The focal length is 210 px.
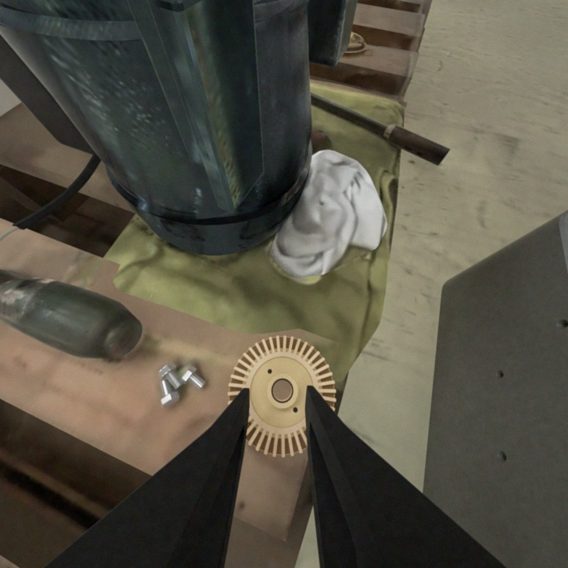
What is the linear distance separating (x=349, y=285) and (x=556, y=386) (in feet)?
0.713

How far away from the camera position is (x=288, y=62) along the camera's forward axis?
0.267 feet

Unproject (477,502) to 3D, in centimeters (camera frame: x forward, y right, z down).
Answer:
(21.6, 19.6, 22.1)

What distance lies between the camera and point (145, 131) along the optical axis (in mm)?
81

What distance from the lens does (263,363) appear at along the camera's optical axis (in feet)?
0.408

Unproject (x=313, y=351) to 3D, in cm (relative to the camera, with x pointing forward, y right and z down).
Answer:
(13.0, 1.8, 4.1)

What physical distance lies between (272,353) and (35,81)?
185 mm

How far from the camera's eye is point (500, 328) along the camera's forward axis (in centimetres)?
26.1

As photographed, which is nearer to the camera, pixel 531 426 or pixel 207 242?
pixel 207 242

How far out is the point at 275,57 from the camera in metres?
0.076

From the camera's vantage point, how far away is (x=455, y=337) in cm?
32.6

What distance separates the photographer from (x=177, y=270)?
0.500 feet

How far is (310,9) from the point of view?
3.91 inches

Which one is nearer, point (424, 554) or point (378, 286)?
point (424, 554)

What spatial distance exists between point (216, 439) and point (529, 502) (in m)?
0.288

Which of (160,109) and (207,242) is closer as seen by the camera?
(160,109)

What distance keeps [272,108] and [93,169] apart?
0.107 metres
